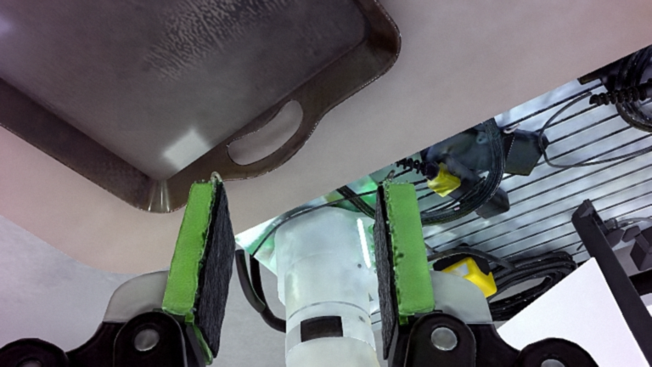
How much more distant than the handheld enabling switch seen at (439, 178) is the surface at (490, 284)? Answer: Around 16.1 centimeters deeper.
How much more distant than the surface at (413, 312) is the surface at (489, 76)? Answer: Around 33.0 centimeters deeper.
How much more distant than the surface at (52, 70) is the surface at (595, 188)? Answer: Around 34.9 centimeters deeper.
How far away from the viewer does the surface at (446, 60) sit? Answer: It's about 41.8 centimeters away.
